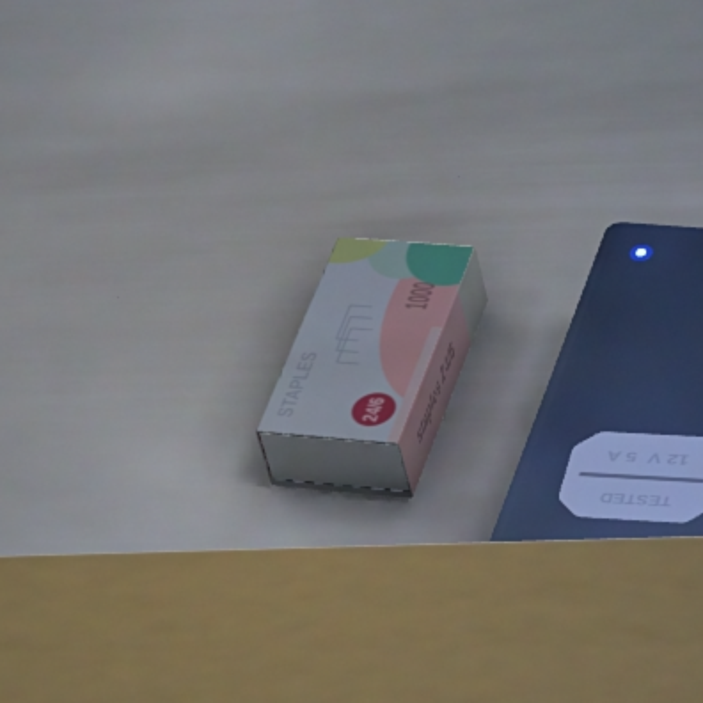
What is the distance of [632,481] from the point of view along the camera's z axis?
0.757 m

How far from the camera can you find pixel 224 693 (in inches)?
12.50

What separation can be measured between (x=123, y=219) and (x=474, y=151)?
0.078 metres

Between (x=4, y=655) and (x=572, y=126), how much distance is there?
22.41 inches

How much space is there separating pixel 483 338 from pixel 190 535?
2.96 inches

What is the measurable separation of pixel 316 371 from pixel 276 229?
6.7cm

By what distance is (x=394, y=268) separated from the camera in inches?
32.98

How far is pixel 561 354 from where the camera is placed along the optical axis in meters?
0.785

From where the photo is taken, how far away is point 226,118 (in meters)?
0.909

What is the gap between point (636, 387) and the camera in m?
0.775

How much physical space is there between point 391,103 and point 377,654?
58.9 cm

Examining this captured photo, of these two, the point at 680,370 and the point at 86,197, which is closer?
the point at 680,370

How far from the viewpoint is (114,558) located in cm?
33.0

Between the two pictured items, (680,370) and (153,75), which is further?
(153,75)

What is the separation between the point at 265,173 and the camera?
0.893 metres

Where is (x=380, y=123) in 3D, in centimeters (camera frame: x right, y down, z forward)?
(0.6, -5.0, 89.7)

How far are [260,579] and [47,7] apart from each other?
635mm

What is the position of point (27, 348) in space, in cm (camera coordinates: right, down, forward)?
(-6.9, -0.1, 86.8)

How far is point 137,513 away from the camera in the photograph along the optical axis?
826mm

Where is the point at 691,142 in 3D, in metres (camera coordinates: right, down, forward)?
(0.072, -0.044, 0.873)
